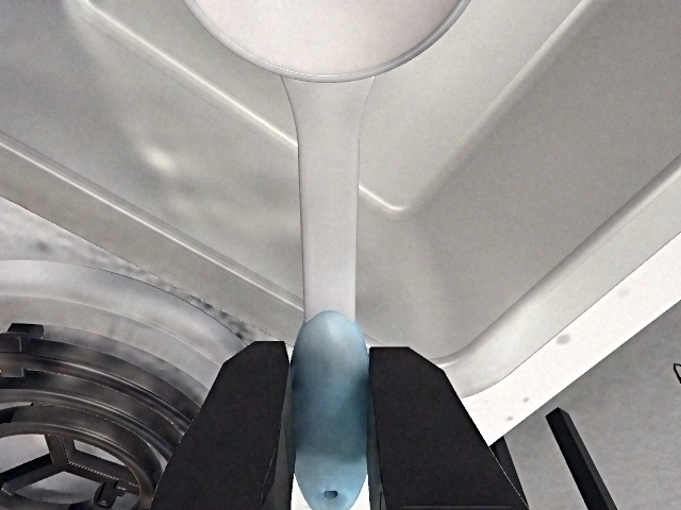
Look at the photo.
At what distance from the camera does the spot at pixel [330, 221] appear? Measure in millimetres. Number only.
82
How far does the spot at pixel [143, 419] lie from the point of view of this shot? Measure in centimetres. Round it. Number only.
14
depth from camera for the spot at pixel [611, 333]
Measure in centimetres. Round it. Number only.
15
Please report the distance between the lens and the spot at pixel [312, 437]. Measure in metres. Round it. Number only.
0.10
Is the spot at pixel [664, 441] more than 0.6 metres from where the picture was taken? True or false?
true
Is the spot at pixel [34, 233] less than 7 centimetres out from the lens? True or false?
false
